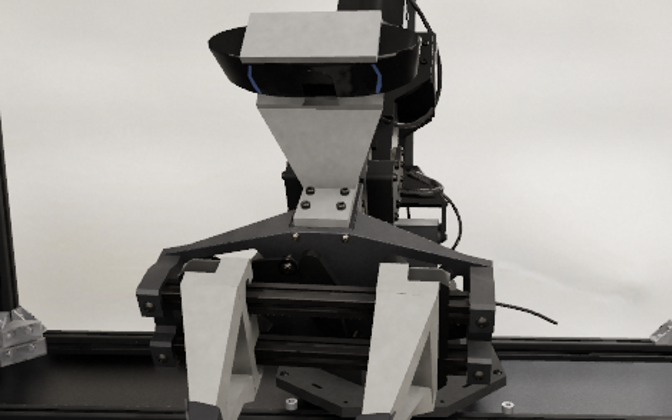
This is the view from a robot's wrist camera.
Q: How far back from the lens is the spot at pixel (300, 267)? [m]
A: 0.328 m
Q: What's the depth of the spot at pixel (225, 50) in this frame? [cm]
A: 31.0 cm
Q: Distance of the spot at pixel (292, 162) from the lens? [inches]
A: 13.4 in
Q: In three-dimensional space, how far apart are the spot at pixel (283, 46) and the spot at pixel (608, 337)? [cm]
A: 60.7 cm
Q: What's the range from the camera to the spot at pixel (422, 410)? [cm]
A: 30.6 cm
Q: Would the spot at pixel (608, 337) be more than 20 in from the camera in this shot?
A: yes
